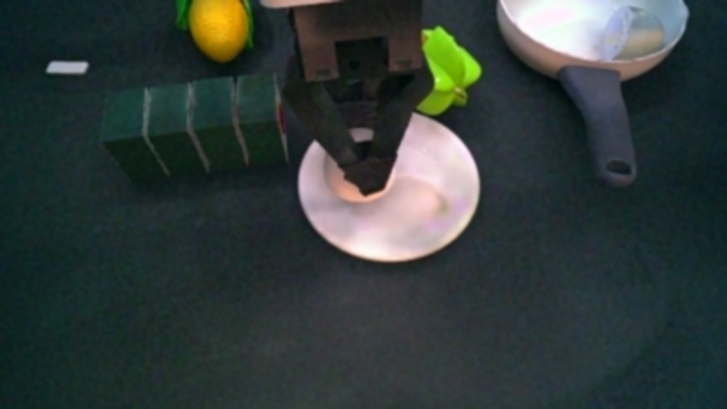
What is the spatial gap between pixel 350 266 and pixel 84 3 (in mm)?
300

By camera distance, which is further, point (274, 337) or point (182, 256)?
point (182, 256)

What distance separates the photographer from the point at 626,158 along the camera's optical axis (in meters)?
0.231

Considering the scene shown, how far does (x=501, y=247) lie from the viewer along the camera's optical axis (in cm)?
25.0

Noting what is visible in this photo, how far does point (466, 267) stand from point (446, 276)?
1.2cm

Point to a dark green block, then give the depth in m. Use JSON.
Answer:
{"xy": [129, 124], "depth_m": 0.245}

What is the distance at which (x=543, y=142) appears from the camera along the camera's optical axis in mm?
287

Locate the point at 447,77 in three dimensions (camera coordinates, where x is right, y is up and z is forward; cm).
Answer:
(4.7, 7.1, 26.4)

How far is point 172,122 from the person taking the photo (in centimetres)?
24.6

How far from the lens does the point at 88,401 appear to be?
0.211 metres

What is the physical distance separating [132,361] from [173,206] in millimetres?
84

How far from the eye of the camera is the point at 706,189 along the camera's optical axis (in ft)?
0.883

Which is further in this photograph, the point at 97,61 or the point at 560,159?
the point at 97,61

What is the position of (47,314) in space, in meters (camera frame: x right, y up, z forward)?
(-0.155, -0.054, 0.232)

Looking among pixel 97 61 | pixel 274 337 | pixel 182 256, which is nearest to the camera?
pixel 274 337

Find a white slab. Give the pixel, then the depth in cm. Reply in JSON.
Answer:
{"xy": [74, 67], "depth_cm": 32.0}

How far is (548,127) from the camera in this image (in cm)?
29.4

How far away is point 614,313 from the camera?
23.1 centimetres

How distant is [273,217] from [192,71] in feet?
0.435
